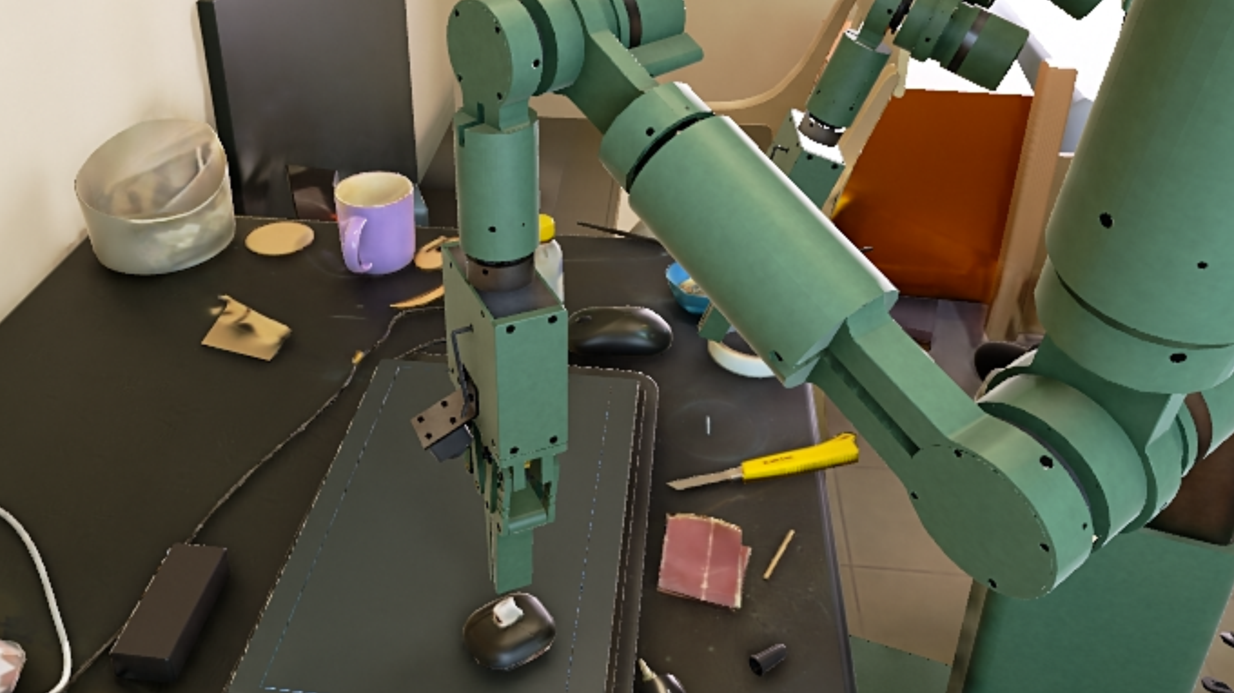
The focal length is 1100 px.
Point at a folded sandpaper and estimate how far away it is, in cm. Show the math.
Location: (705, 545)
Opposite edges: (695, 598), (712, 517)
Size in pixels = √((712 − 695)² + (598 − 517)²) = 83 px
Real size ≈ 6.5 cm
Distance = focal length × real size / size in pixels = 1100 × 6.5 / 83 = 86.1 cm
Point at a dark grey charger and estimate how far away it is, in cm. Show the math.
Location: (147, 652)
Opposite edges: (137, 678), (203, 546)
Size in pixels = √((203 − 137)² + (678 − 546)²) = 148 px
Real size ≈ 10.6 cm
Distance = focal length × real size / size in pixels = 1100 × 10.6 / 148 = 78.8 cm
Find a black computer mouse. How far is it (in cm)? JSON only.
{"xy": [599, 329], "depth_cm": 108.7}
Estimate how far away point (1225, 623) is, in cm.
173.3
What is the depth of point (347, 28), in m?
2.31
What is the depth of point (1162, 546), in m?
0.73
